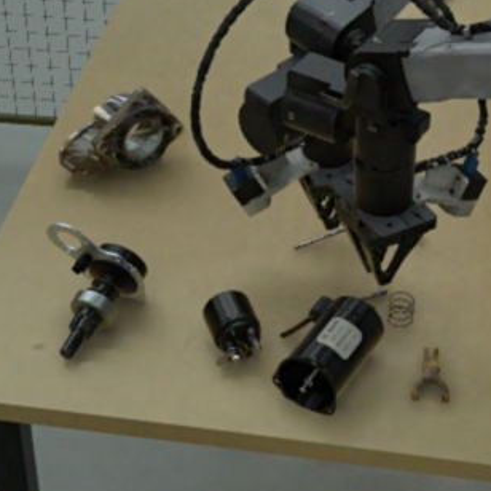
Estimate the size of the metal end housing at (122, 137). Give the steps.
Physical span ≈ 11.6 cm
Edges: (87, 175), (158, 100)
Apparent span = √((158 - 87)² + (175 - 100)²) = 103 px
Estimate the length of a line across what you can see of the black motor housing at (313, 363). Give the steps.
Physical span ≈ 12.1 cm
Edges: (290, 400), (355, 298)
Apparent span = √((355 - 290)² + (400 - 298)²) = 121 px
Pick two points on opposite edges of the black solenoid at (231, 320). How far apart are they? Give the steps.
Physical span ≈ 6.9 cm
Edges: (223, 291), (240, 354)
Apparent span = √((240 - 223)² + (354 - 291)²) = 65 px
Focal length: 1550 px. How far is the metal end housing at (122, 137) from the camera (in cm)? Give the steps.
Depth = focal length × physical span / apparent span = 1550 × 11.6 / 103 = 174.6 cm
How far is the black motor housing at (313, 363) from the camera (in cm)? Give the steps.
Depth = focal length × physical span / apparent span = 1550 × 12.1 / 121 = 155.0 cm
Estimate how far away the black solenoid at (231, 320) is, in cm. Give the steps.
Depth = focal length × physical span / apparent span = 1550 × 6.9 / 65 = 164.5 cm
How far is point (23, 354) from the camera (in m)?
1.55
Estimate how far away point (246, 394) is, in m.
1.54
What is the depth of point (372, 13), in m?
1.53
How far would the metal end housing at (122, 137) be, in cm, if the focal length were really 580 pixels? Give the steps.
Depth = focal length × physical span / apparent span = 580 × 11.6 / 103 = 65.3 cm
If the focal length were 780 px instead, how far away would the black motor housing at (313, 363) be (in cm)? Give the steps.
Depth = focal length × physical span / apparent span = 780 × 12.1 / 121 = 78.0 cm
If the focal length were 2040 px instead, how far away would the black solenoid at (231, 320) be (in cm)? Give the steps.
Depth = focal length × physical span / apparent span = 2040 × 6.9 / 65 = 216.6 cm
